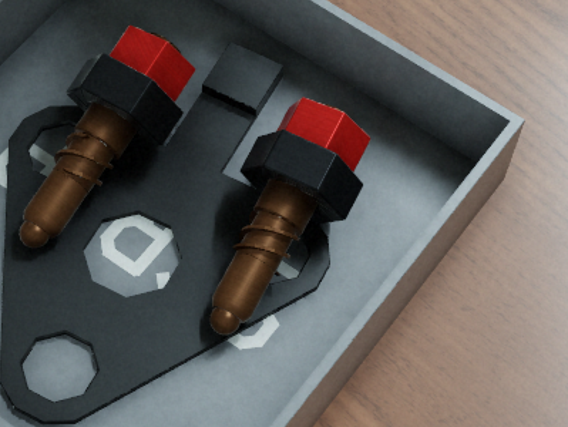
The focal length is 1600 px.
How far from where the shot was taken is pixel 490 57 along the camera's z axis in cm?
65.7

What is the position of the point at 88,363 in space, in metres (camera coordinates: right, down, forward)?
(-0.069, 0.053, 0.569)

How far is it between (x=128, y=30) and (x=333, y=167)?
0.094 m

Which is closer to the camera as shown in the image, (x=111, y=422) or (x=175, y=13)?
(x=111, y=422)

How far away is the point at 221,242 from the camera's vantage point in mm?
594

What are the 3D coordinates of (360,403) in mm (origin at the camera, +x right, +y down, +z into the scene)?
(28, 68, 575)

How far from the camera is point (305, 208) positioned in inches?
22.68

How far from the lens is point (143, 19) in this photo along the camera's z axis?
0.647m

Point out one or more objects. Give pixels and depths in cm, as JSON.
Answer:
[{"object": "nut", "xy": [268, 151], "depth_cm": 57.2}, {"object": "rusty stud", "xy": [237, 286], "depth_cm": 56.6}, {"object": "locknut", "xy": [148, 63], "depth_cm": 58.5}]

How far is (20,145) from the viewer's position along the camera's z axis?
1.998 feet

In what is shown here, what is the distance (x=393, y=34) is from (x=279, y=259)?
13.2cm

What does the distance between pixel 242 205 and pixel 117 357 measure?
0.078 m

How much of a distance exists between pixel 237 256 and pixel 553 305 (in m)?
0.122

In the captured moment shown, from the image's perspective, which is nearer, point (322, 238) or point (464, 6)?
point (322, 238)

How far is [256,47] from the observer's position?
0.643m

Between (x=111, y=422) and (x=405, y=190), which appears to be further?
(x=405, y=190)

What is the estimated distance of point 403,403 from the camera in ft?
1.891

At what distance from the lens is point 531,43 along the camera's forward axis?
0.662m
